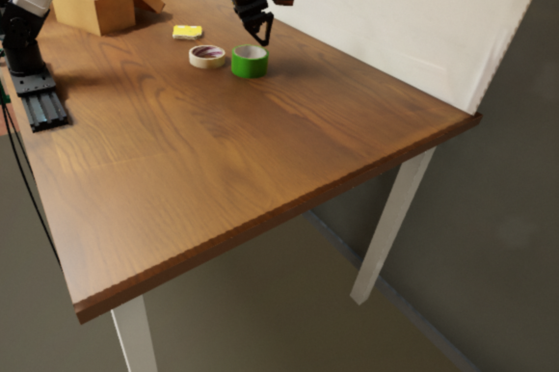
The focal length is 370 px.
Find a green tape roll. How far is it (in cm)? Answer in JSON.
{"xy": [256, 59], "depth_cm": 85.0}
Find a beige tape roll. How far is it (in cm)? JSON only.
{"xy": [212, 61], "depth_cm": 89.6}
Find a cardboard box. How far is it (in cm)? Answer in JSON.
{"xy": [105, 7], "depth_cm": 100.6}
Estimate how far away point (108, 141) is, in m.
0.644
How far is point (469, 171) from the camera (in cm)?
90.5
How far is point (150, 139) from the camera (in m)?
0.657
